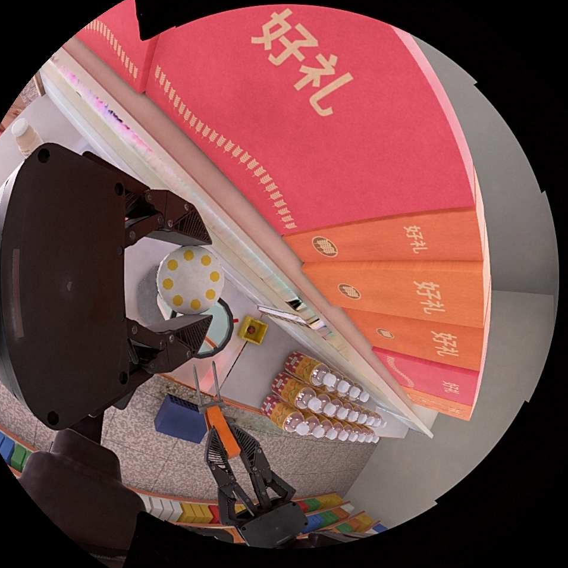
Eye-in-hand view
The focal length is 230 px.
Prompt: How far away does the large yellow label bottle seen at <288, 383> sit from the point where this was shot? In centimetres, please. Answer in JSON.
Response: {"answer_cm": 61.8}

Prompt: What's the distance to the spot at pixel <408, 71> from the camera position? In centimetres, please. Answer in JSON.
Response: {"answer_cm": 10.0}

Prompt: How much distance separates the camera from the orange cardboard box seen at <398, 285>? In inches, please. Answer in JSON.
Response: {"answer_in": 12.1}

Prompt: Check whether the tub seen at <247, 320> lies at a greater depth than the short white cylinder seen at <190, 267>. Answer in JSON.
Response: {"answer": true}

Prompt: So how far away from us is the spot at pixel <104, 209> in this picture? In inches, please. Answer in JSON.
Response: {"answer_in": 2.3}

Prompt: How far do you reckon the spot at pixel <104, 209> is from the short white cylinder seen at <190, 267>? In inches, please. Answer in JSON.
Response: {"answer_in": 5.0}

